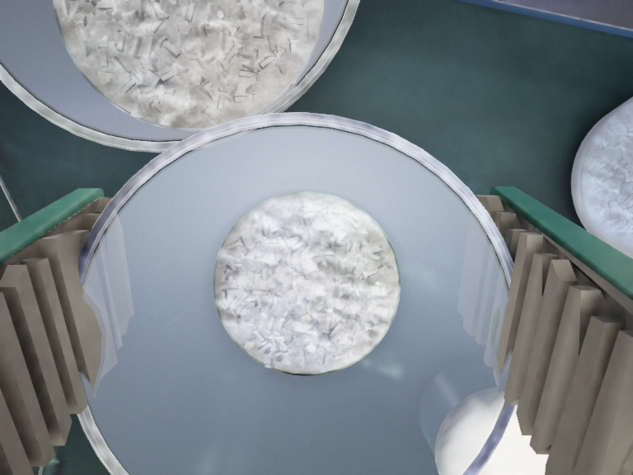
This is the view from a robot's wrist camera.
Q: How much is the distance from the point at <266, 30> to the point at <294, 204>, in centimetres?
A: about 3.6 centimetres
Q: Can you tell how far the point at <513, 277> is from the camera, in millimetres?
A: about 60 millimetres
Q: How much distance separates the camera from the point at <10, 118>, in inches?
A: about 4.6 inches
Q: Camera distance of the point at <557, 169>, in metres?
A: about 0.119 metres
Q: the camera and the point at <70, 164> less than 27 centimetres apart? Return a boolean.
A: true
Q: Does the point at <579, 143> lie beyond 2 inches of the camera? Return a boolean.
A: true
